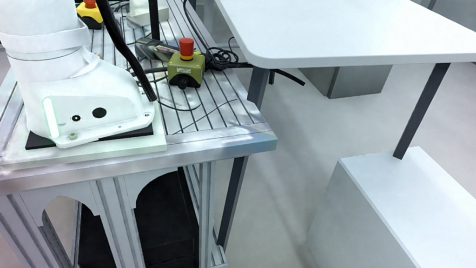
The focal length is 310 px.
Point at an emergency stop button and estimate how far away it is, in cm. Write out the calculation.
Position in the image: (180, 65)
Opposite edges: (186, 37), (186, 87)
Size in pixels = 87 - 37 = 50 px
Actual size: about 11.3 cm
Depth = focal length * actual size / size in pixels = 310 * 11.3 / 50 = 70.1 cm
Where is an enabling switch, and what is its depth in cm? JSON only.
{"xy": [166, 50], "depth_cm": 79.5}
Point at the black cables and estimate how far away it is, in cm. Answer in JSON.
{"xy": [214, 63], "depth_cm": 69.3}
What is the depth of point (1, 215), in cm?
55.8
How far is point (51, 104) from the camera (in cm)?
48.7
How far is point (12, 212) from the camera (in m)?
0.551
